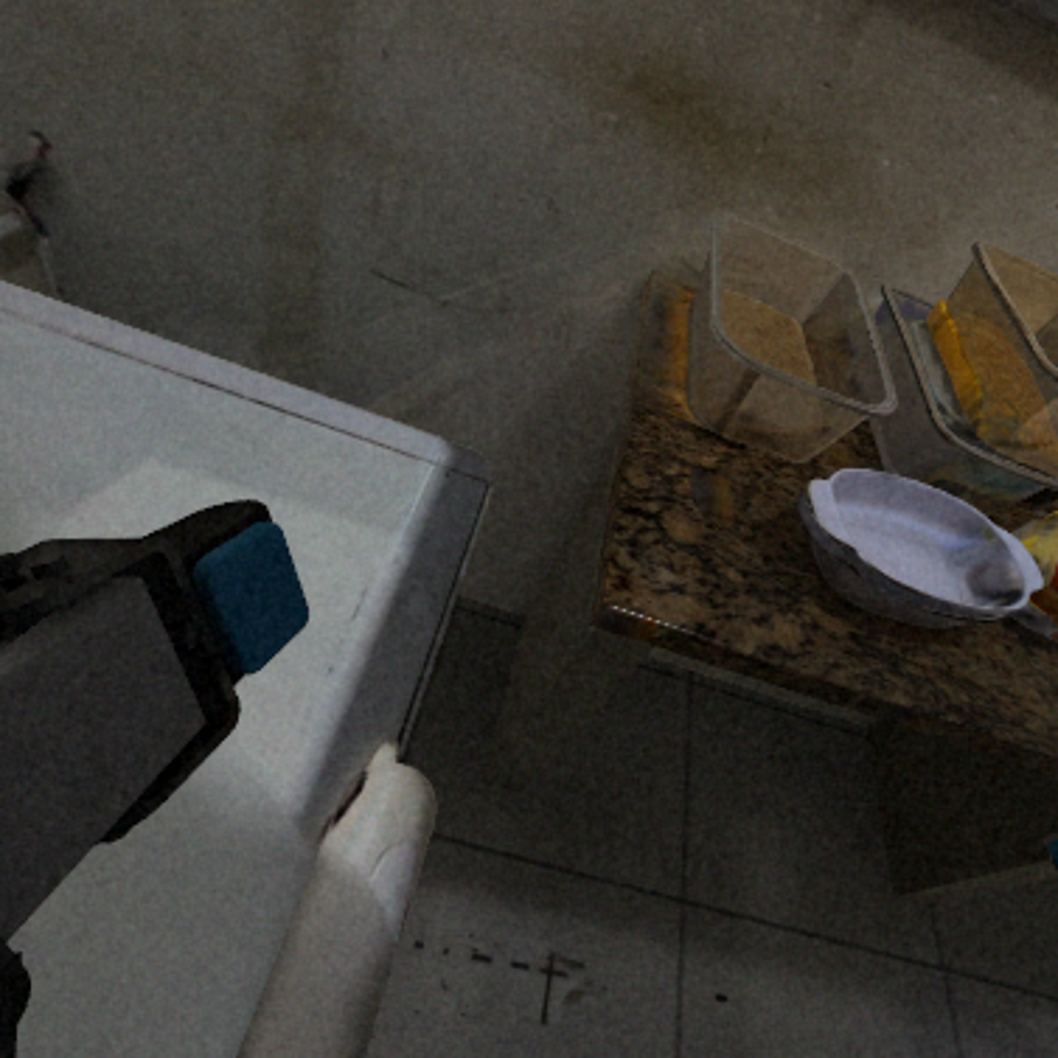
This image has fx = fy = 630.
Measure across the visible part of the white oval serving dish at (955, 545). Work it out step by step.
Actual size: about 22.3 cm
Edges: (805, 486), (1029, 598)
Size in pixels = sqrt((1029 - 805)^2 + (598 - 486)^2) = 250 px
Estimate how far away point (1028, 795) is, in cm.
116.9
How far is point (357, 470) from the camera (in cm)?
47.8
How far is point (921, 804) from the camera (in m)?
1.392
